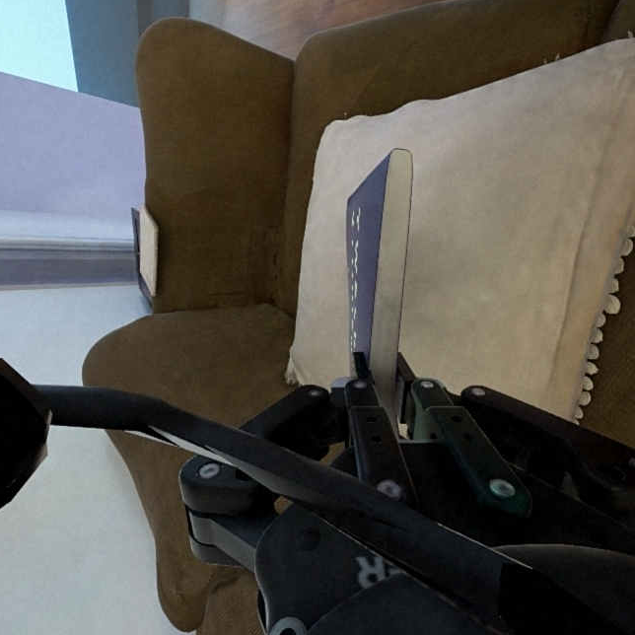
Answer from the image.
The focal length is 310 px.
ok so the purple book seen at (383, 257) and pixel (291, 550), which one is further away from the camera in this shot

The purple book seen at (383, 257) lies farther out.

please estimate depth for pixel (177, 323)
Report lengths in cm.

It's 71.4 centimetres away.

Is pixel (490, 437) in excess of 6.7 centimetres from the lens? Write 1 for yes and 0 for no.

1

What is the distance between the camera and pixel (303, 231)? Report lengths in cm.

The depth is 69.0 centimetres.

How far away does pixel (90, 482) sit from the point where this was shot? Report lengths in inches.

Roughly 30.8 inches from the viewpoint.

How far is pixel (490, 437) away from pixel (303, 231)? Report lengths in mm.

The distance is about 626 millimetres.

